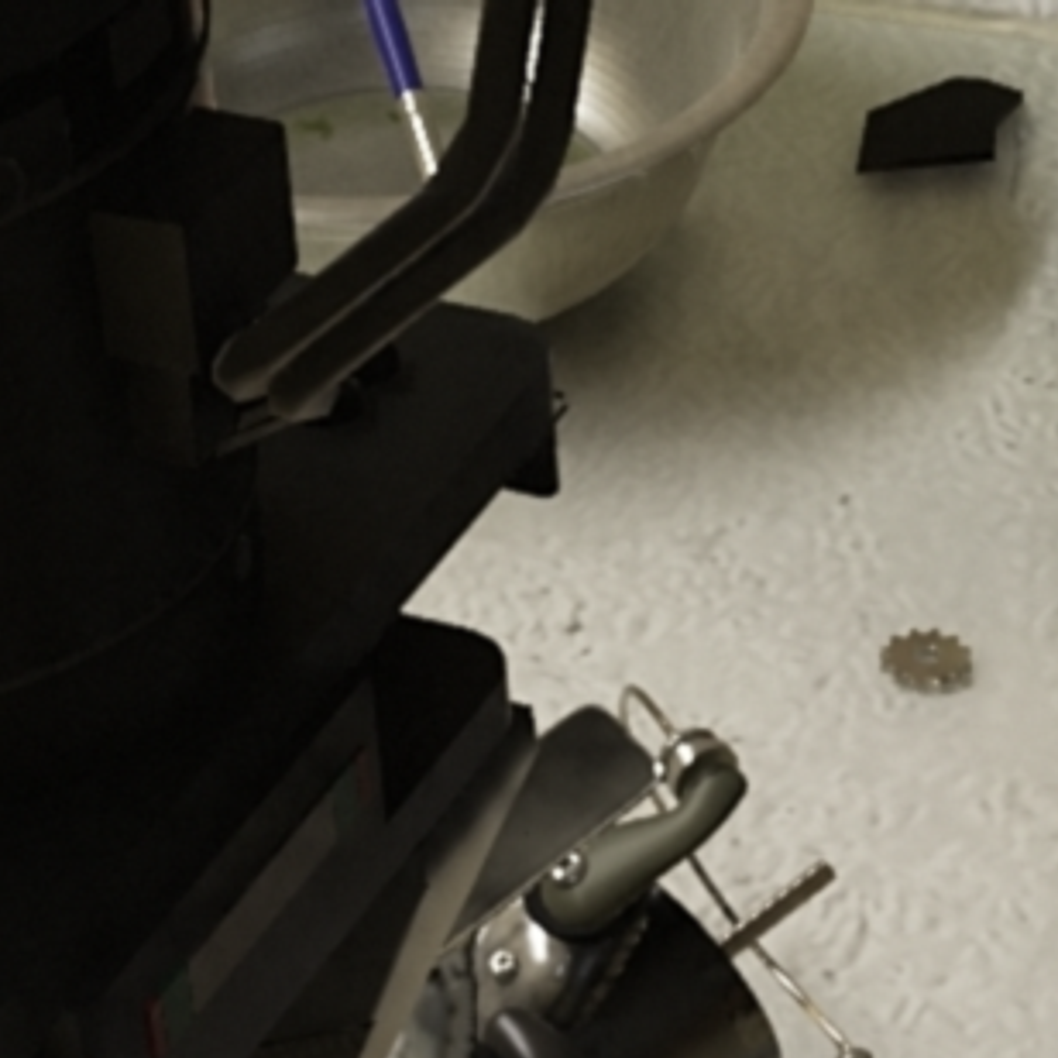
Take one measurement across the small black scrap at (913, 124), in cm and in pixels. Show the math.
True size ≈ 2.4 cm
Opposite edges: (862, 129), (1009, 115)
Size in pixels = √((1009 − 862)² + (129 − 115)²) = 148 px
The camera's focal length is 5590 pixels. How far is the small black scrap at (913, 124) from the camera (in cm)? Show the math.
Depth = focal length × true size ÷ size in pixels = 5590 × 2.4 ÷ 148 = 90.6 cm
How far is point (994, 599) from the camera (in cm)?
83.3
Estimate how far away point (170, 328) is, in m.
0.38
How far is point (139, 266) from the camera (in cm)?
37.4
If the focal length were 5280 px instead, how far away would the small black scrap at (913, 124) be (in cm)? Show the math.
Depth = focal length × true size ÷ size in pixels = 5280 × 2.4 ÷ 148 = 85.6 cm
